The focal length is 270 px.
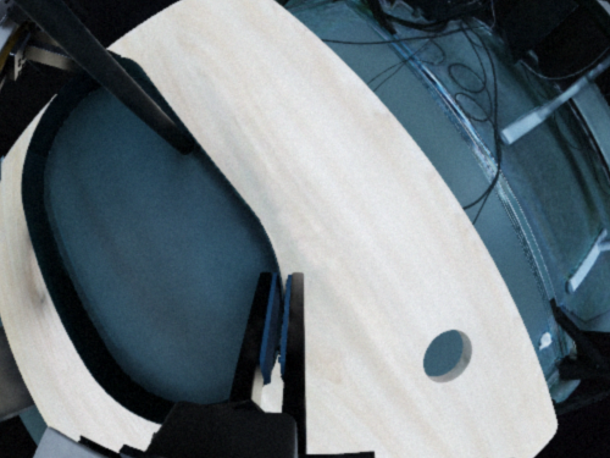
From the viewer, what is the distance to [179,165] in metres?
0.167

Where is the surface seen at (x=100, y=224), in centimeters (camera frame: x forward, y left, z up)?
(16.2, 15.3, 0.3)

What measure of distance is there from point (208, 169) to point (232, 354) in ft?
0.386

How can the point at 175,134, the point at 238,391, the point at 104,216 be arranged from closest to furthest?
the point at 238,391
the point at 175,134
the point at 104,216

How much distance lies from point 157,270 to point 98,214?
0.237ft

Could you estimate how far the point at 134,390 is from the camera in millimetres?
137

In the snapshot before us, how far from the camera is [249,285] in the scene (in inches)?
6.08

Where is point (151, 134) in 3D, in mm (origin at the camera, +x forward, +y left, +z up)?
(172, 115, 69)

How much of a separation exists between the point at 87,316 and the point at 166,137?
146mm

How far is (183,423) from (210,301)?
0.409 ft

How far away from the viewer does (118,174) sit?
168 mm

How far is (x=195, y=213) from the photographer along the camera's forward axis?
0.162m

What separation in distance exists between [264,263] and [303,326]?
0.192 feet

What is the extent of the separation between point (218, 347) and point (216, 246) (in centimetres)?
6.2

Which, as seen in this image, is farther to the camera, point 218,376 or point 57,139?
point 57,139

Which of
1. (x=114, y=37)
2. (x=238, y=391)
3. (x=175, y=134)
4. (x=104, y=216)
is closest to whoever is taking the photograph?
(x=238, y=391)

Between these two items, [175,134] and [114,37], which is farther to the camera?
[114,37]

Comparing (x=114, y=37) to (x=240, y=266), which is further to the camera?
(x=114, y=37)

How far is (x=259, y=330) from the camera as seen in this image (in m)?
0.104

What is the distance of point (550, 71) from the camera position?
0.883m

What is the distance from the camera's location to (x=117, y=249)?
0.523 ft

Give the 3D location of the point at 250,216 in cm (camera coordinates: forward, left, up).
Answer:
(16.0, 3.3, 0.7)

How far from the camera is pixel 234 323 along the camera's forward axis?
0.496ft
